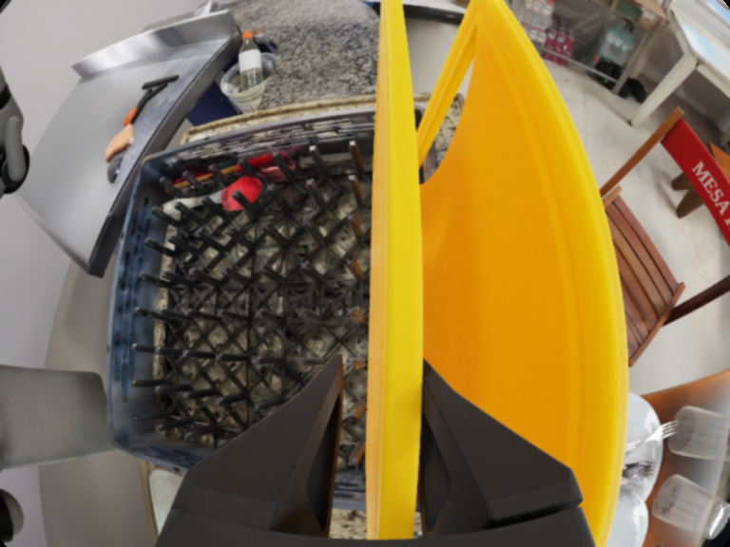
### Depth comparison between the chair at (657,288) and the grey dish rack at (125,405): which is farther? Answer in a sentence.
As for the chair at (657,288) and the grey dish rack at (125,405), the farther away is the chair.

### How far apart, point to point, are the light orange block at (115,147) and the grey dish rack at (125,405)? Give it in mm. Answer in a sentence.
The distance of the light orange block at (115,147) from the grey dish rack at (125,405) is about 665 mm.

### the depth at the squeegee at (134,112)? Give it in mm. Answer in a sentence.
The camera sees the squeegee at (134,112) at a depth of 626 mm.

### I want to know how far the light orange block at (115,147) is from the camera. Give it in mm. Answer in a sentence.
Measured from the camera, the light orange block at (115,147) is 597 mm away.

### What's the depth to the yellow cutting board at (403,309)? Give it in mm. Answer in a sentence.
In camera coordinates, the yellow cutting board at (403,309) has a depth of 89 mm.

